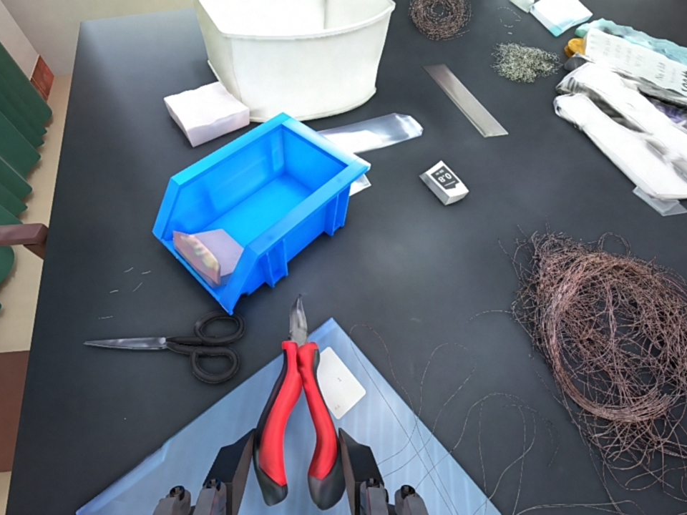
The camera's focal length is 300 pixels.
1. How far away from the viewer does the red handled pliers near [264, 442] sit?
163 mm
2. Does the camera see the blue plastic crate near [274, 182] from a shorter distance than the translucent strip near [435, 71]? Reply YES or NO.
YES
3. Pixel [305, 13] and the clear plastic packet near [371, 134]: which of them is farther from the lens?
pixel [305, 13]
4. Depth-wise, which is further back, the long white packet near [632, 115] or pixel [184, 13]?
pixel [184, 13]
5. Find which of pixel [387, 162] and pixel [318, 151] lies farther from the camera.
pixel [387, 162]
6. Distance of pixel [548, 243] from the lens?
367 mm
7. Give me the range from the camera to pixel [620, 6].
777 mm
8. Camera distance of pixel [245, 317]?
278 mm
